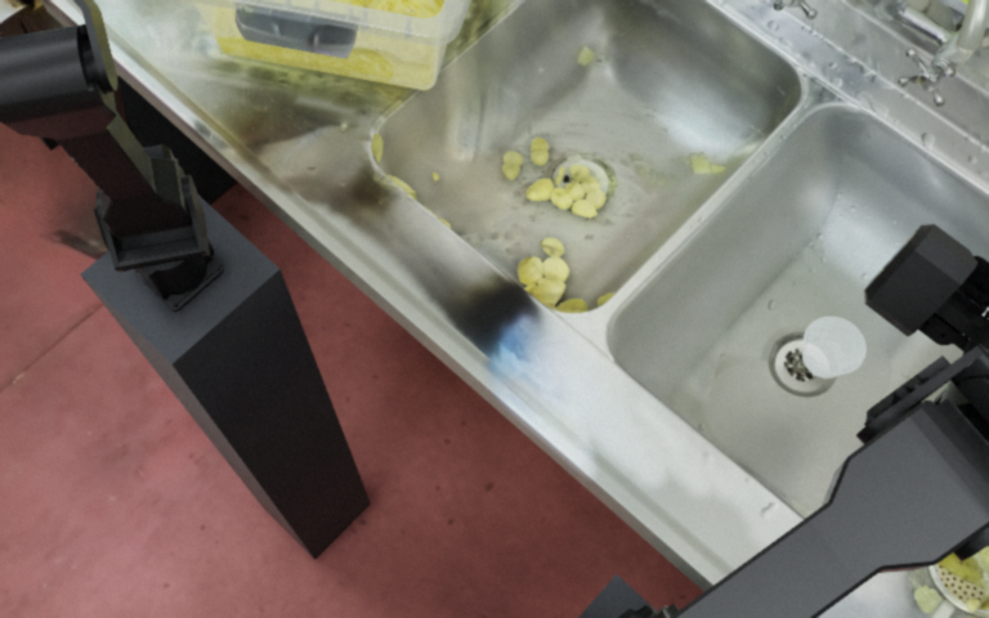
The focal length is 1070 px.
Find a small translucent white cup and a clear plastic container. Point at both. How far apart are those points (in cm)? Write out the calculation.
Small translucent white cup: pixel (846, 352), depth ≈ 119.8 cm
Clear plastic container: pixel (310, 31), depth ≈ 102.0 cm
Difference in the image plane ≈ 65.2 cm
Depth difference = 119.8 - 102.0 = 17.8 cm
Distance = sqrt(difference in the image plane^2 + depth difference^2) = sqrt(65.2^2 + 17.8^2) = 67.6 cm
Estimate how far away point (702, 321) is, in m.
1.213
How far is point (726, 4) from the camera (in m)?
1.208
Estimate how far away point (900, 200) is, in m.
1.209
